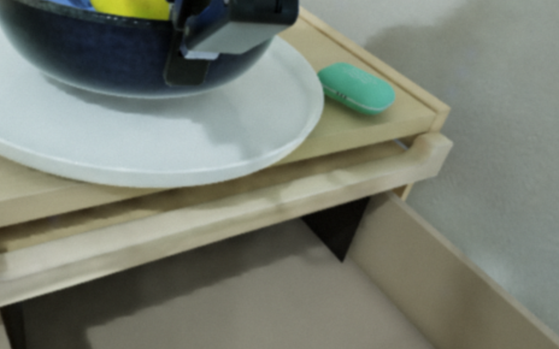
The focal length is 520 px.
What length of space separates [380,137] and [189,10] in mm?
220

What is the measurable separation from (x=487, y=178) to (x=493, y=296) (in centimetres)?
17.6

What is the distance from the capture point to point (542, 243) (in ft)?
1.69

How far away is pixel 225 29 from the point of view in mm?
191

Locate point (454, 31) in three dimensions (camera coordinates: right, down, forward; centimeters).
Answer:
(18.1, -14.8, 54.4)

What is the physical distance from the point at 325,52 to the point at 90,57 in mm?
271

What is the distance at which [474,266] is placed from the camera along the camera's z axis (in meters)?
0.42

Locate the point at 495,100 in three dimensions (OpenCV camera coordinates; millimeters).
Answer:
(213, -74, 523)

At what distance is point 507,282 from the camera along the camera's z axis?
0.55 m

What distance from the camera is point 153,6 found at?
307 mm

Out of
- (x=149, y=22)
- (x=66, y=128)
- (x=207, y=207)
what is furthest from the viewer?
(x=207, y=207)

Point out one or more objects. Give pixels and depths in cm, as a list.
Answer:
- mint earbud case (363, 92): 38.9 cm

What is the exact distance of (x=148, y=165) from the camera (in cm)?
27.7

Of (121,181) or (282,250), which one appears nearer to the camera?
(121,181)

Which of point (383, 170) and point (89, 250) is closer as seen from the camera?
point (89, 250)

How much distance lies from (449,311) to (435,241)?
2.33 inches

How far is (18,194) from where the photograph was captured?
24.8 cm

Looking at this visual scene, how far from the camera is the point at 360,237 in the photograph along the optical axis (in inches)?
20.00
